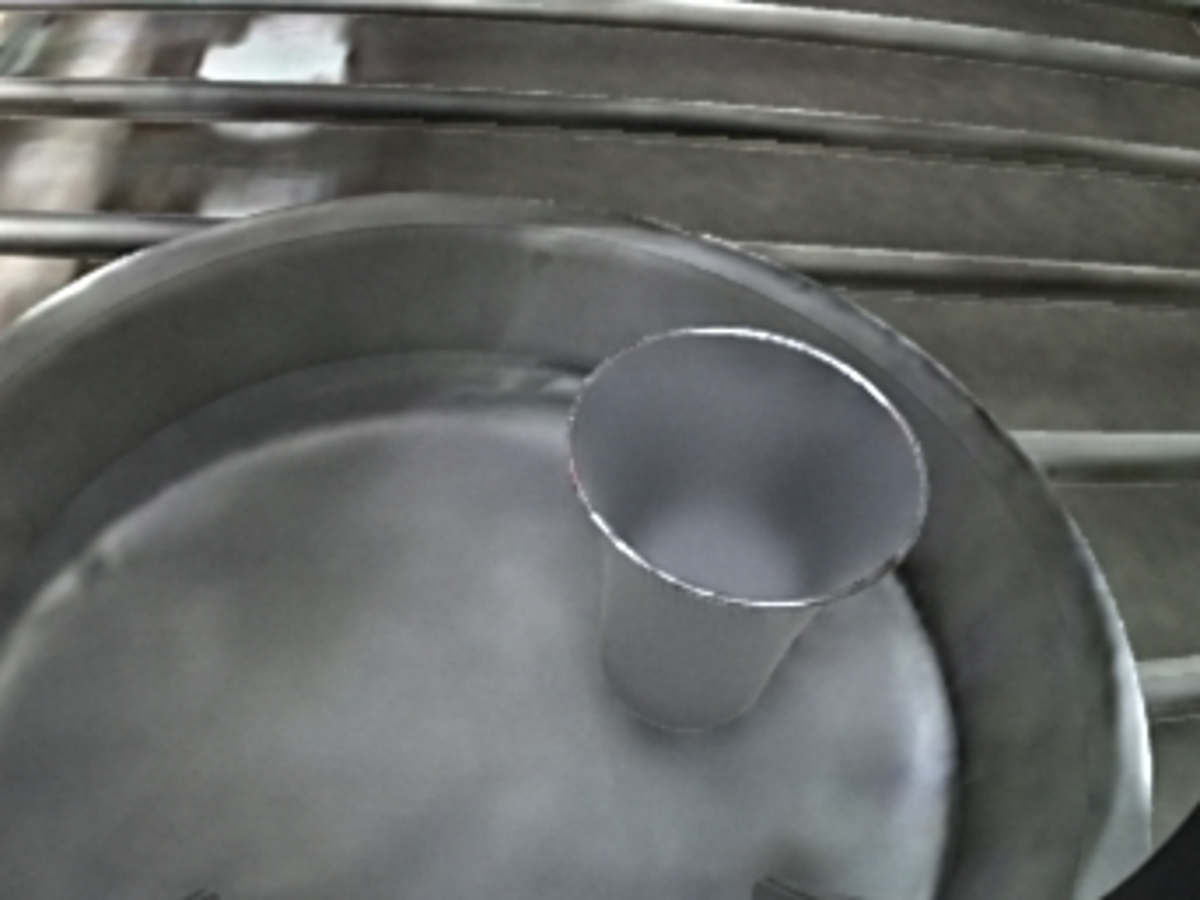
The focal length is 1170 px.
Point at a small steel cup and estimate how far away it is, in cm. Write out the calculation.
Location: (771, 439)
Opposite edges: (602, 603), (850, 367)
Span in pixels = √((850 − 602)² + (603 − 367)²) = 342 px
Real span ≈ 6.4 cm
Depth = focal length × real span ÷ span in pixels = 1170 × 6.4 ÷ 342 = 21.9 cm
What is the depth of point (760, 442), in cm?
22.2
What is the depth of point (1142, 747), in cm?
18.6
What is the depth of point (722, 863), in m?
0.204
